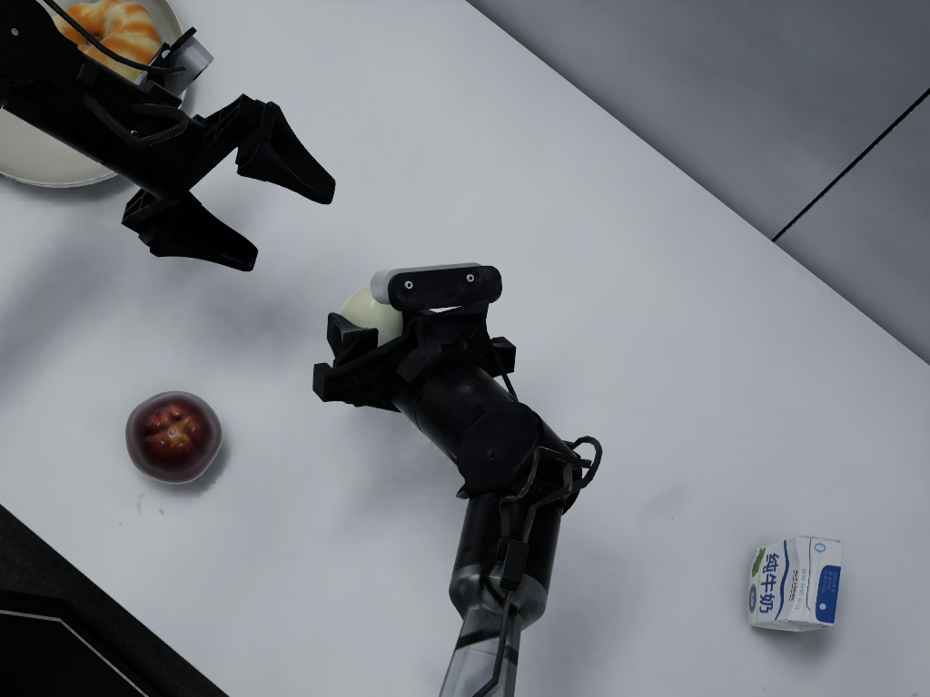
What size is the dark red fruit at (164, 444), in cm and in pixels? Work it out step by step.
Real size ≈ 7.3 cm
Opposite edges: (139, 470), (206, 402)
Apparent size = √((206 - 139)² + (470 - 402)²) = 95 px
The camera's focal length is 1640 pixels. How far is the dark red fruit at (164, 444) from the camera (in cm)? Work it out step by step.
Depth = focal length · real size / apparent size = 1640 · 7.3 / 95 = 126.0 cm
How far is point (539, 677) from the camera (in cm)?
129.3
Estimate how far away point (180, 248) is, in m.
1.127
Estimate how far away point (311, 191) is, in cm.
108.5
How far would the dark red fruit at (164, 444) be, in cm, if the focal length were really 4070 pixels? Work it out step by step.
Depth = focal length · real size / apparent size = 4070 · 7.3 / 95 = 312.7 cm
